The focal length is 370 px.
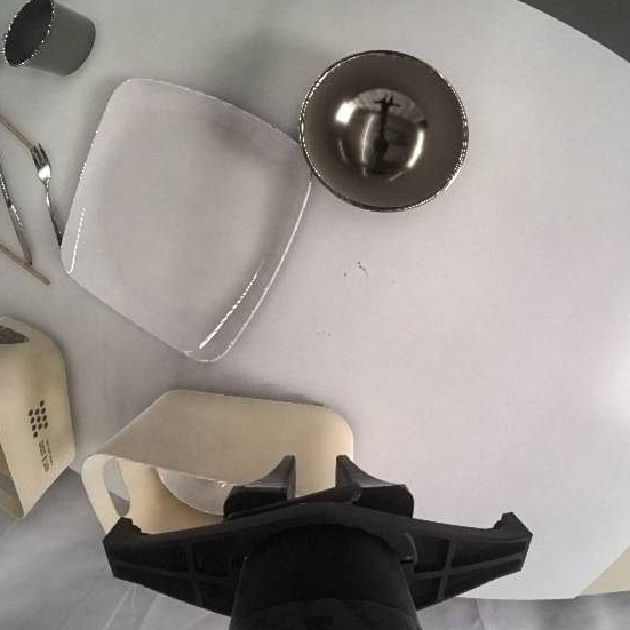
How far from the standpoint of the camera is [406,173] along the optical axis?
0.909 feet

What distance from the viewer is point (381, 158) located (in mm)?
284

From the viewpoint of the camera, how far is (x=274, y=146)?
290 millimetres

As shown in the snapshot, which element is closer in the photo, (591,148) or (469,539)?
(469,539)

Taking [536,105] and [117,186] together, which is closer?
[536,105]

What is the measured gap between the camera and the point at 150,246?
1.120 feet

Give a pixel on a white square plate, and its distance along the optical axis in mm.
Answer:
[141,206], 330 mm

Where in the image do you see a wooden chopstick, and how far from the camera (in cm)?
(30,269), 37.5 cm

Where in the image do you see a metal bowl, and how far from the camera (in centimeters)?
(381,116), 27.2 centimeters

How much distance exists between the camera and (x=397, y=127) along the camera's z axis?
0.273m

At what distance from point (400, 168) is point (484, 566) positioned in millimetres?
273

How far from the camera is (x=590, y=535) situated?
1.289 ft

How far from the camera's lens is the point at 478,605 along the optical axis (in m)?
0.491

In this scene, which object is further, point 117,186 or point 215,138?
point 117,186

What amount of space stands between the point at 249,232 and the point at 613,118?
0.376 metres

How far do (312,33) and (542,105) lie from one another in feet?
0.712

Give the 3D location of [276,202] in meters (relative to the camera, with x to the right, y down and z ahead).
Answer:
(-0.033, -0.097, 0.311)

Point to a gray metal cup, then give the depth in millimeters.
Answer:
(41,36), 260 millimeters

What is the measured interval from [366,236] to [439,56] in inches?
7.03

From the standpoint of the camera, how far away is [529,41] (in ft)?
0.774

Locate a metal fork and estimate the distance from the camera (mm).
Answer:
[42, 175], 338 mm

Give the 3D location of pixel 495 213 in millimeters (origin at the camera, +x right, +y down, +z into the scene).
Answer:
(159, -88, 293)
